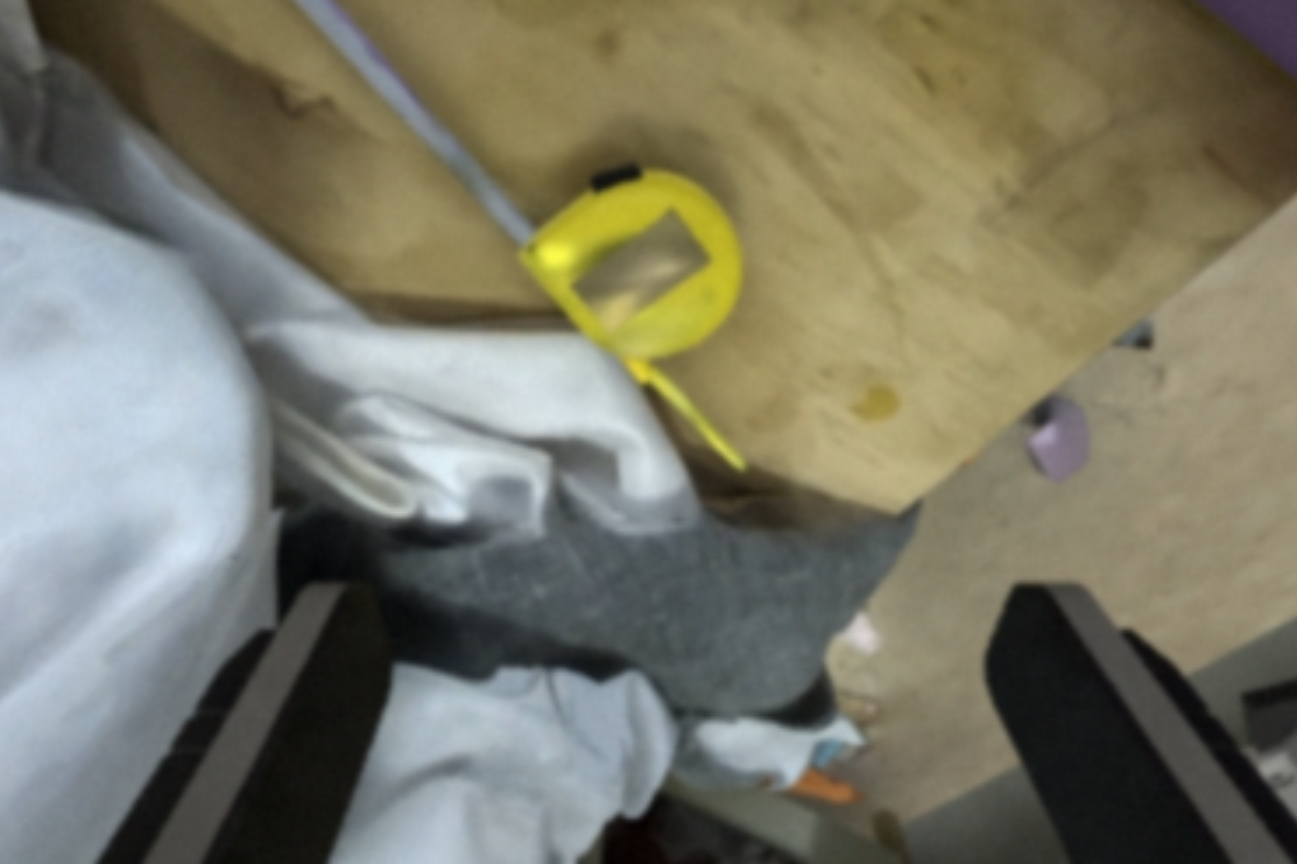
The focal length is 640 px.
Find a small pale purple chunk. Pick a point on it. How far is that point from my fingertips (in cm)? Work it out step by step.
Where the fingertips would meet: at (688, 591), depth: about 9.4 cm
Small pale purple chunk: at (1064, 449), depth: about 107.3 cm
Ahead = object depth - fingertip depth = 107.3 - 9.4 = 97.9 cm
Right of the fingertips: about 69.0 cm
Down from the fingertips: about 11.0 cm
Total distance = sqrt(ahead^2 + right^2 + down^2) = sqrt(97.9^2 + 69.0^2 + 11.0^2) = 120.3 cm
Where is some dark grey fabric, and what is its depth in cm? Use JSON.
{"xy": [742, 610], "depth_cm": 26.3}
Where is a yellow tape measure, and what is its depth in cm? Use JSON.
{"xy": [641, 243], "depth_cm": 19.3}
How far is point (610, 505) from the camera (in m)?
0.251
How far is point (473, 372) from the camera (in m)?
0.224
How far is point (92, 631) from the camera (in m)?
0.115
